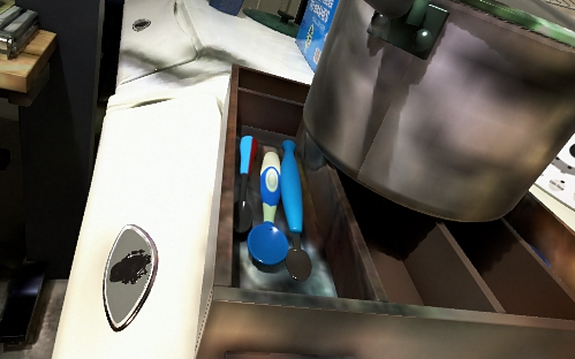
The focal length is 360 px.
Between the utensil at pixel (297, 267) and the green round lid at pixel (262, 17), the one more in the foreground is the utensil.
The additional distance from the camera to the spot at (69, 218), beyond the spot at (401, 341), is 0.867 meters.
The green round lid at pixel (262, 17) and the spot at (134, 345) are 0.965 meters apart.
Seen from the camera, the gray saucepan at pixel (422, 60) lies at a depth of 0.188 meters.
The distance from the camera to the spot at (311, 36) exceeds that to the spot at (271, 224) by 0.570 meters.
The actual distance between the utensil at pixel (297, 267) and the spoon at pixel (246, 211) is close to 0.051 meters.
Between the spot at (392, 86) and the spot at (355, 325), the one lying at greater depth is the spot at (392, 86).
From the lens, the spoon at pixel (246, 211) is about 0.224 meters away.
